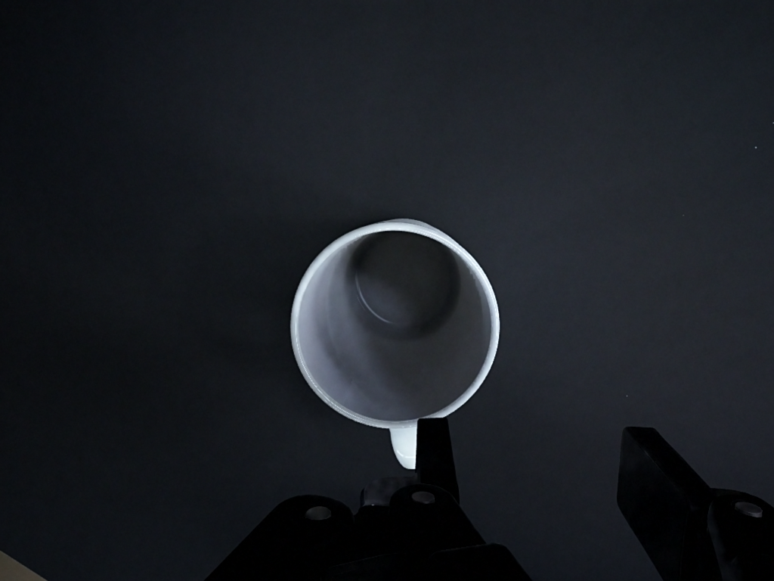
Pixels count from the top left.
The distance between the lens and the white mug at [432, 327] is 37.3 centimetres.
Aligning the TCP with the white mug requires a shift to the left.
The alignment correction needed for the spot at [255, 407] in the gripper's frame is 12.2 centimetres to the left and 7.7 centimetres down.
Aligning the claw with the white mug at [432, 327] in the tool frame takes 1.4 centimetres to the left and 2.2 centimetres down.
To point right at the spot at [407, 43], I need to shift 2.9 centimetres to the left and 13.6 centimetres up.
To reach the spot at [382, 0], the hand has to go left.
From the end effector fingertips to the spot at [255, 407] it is 26.6 centimetres.
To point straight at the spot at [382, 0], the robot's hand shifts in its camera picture up.
